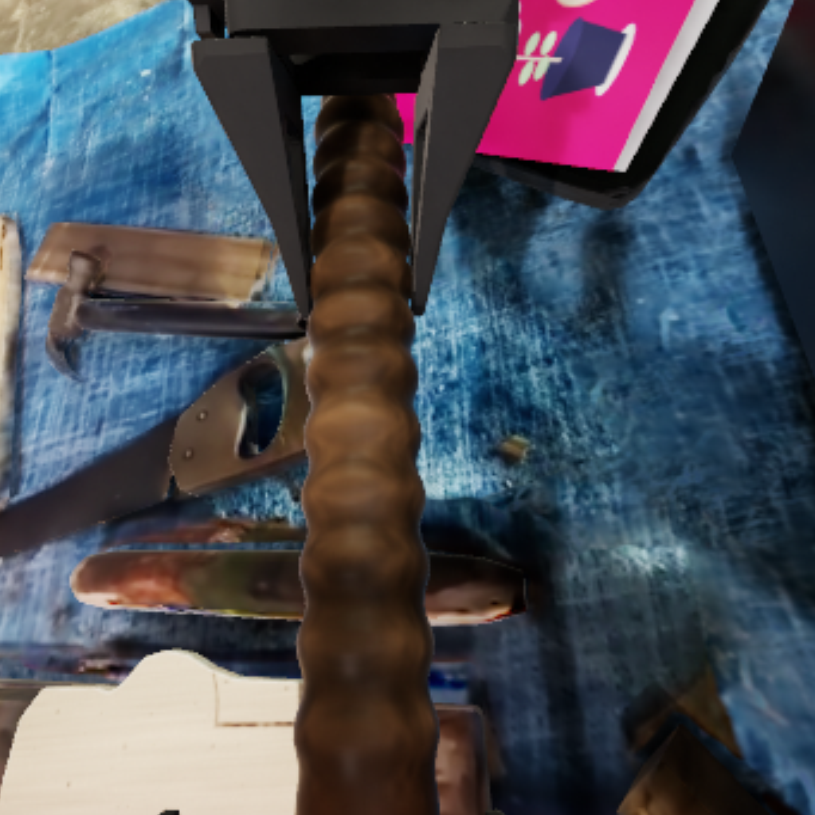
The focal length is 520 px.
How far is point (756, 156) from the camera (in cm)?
30.8
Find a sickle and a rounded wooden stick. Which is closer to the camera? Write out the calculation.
Sickle: at (350, 581), depth ≈ 12.0 cm
Rounded wooden stick: at (213, 581), depth ≈ 33.2 cm
Compare the depths: 12.0 < 33.2
Closer: sickle
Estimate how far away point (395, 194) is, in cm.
17.9
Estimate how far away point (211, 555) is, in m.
0.35
